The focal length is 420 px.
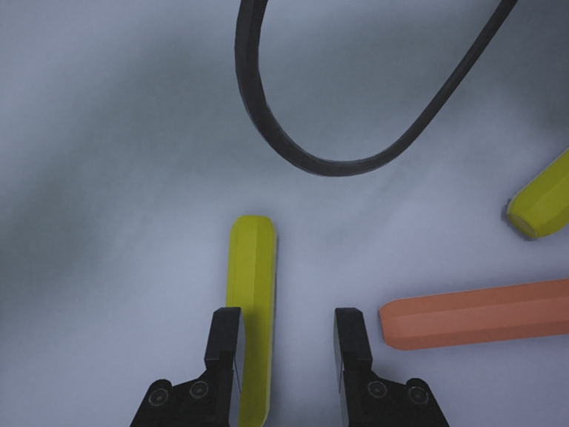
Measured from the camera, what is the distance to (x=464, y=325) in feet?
0.490

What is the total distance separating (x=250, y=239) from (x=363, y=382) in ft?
0.244

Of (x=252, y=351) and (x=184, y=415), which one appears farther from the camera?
(x=252, y=351)

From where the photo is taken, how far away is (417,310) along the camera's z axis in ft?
0.505

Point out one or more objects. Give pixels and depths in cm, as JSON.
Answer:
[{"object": "orange stick", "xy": [461, 319], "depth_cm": 15.0}]

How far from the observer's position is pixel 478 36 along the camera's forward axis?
3.96 inches

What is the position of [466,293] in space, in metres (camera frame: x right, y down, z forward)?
(0.067, 0.029, 0.155)

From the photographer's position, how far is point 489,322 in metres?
0.148

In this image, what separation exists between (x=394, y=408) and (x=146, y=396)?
6.1 centimetres

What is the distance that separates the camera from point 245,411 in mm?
159

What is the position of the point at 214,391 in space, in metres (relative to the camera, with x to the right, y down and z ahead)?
(-0.018, 0.045, 0.106)

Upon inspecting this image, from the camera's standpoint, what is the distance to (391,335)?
6.09 inches

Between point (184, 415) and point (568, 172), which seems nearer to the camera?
point (184, 415)

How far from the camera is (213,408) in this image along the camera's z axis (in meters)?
0.106

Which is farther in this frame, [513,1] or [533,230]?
[533,230]

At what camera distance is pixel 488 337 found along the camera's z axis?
151 millimetres

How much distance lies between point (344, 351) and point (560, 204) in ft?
0.317
